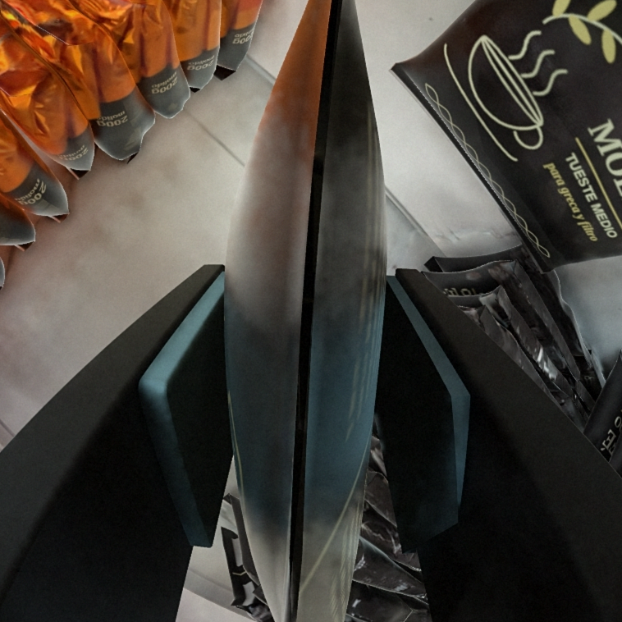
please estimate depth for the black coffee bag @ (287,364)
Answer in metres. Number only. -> 0.021
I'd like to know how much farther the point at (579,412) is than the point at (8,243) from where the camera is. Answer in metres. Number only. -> 0.061
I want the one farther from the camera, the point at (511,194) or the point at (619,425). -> point at (619,425)
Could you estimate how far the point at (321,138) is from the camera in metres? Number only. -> 0.080
